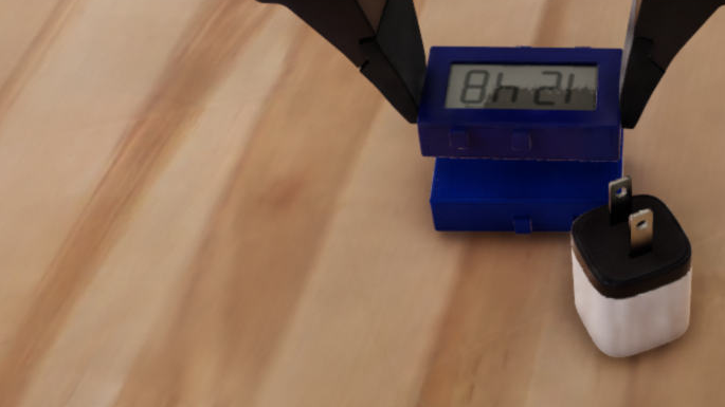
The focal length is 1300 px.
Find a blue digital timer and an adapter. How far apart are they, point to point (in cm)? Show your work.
Blue digital timer: at (489, 104), depth ≈ 37.6 cm
Adapter: at (610, 254), depth ≈ 34.8 cm
Difference across the image ≈ 5.4 cm
Depth difference = 37.6 - 34.8 = 2.8 cm
Straight-line distance = sqrt(difference across the image^2 + depth difference^2) = sqrt(5.4^2 + 2.8^2) = 6.1 cm
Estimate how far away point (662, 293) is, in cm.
34.9
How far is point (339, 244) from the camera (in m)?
0.408
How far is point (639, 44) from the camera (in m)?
0.333
